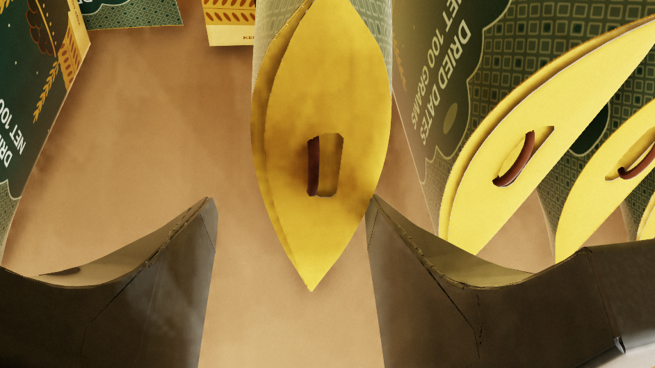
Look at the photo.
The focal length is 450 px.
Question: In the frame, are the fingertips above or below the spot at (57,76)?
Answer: Below

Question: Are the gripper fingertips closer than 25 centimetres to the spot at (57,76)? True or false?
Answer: True

